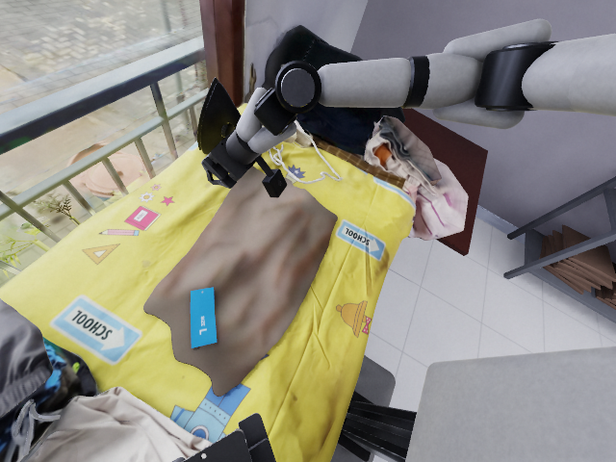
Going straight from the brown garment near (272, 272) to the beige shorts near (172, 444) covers 0.316 meters.
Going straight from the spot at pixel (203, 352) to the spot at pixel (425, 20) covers 1.713 meters.
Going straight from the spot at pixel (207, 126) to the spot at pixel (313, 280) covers 0.433 meters.
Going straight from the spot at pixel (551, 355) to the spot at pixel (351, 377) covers 0.343 meters.
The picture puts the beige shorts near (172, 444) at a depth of 0.381 meters.
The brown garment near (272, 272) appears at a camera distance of 0.567 meters.
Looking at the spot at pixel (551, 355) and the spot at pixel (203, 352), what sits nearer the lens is the spot at pixel (551, 355).
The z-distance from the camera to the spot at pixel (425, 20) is 1.293 meters.
